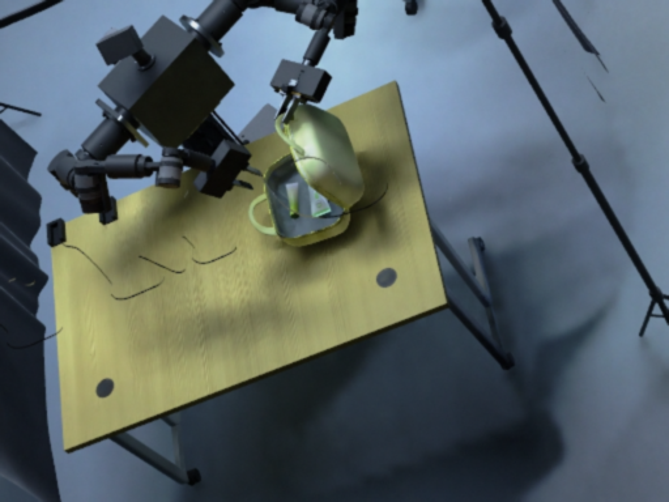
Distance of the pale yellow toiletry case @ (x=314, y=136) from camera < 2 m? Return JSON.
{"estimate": false}

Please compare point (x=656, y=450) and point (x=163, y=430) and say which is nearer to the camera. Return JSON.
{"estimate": "point (x=656, y=450)"}

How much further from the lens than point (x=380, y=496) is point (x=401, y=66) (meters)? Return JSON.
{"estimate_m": 0.83}

